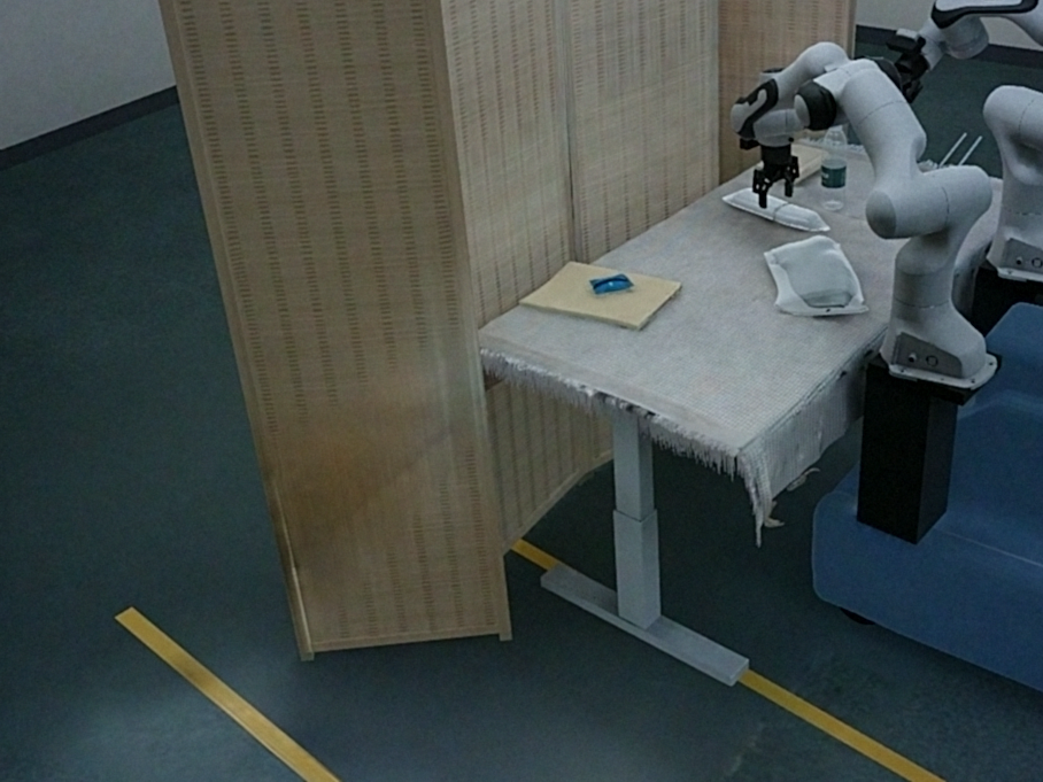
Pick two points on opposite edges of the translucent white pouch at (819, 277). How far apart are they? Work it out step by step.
Real size ~ 16.7 cm
Edges: (777, 286), (853, 271)
Size in the image = sqrt((853 - 777)**2 + (286 - 271)**2) = 77 px
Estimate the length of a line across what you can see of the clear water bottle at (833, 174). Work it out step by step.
Real size ~ 20.6 cm
Edges: (832, 209), (835, 128)
Size in the image = sqrt((835 - 832)**2 + (209 - 128)**2) = 81 px
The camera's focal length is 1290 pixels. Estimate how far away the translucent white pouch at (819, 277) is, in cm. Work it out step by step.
Distance from the camera = focal length * real size / size in the image = 1290 * 16.7 / 77 = 279.8 cm
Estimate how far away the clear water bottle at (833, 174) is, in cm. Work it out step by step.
Distance from the camera = focal length * real size / size in the image = 1290 * 20.6 / 81 = 328.1 cm
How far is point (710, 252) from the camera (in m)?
3.060
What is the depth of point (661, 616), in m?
2.987
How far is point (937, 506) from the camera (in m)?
2.725
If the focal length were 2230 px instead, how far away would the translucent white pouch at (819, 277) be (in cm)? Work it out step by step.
Distance from the camera = focal length * real size / size in the image = 2230 * 16.7 / 77 = 483.6 cm
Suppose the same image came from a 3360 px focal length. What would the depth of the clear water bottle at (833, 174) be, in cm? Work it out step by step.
Distance from the camera = focal length * real size / size in the image = 3360 * 20.6 / 81 = 854.5 cm
